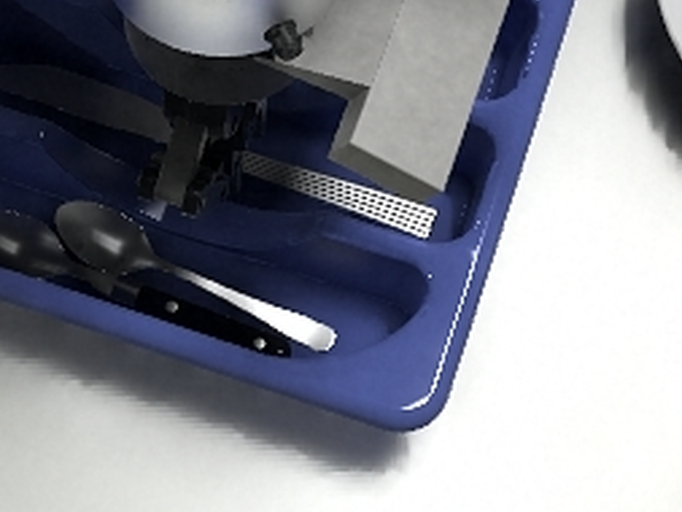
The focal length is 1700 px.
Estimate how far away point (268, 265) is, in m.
0.727
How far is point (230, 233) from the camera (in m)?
0.728
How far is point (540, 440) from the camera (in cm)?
69.8
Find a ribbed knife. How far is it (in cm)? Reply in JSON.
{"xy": [76, 98], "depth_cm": 76.2}
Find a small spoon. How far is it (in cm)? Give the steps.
Pixel: (109, 227)
Endpoints: (56, 214), (328, 350)
Apparent size = √((328 - 56)² + (350 - 214)²) = 304 px
Actual size ≈ 13.0 cm
Distance from the camera = focal length × actual size / apparent size = 1700 × 13.0 / 304 = 72.7 cm
